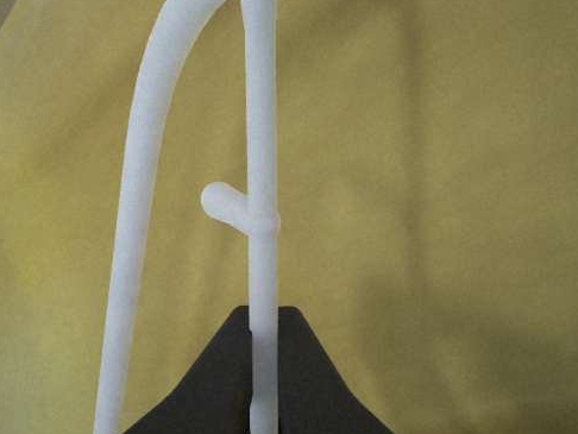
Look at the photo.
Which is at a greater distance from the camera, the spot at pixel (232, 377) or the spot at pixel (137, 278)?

The spot at pixel (137, 278), I'd say.

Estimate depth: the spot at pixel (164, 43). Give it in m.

0.116 m.

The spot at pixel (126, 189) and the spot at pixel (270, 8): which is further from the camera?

the spot at pixel (126, 189)

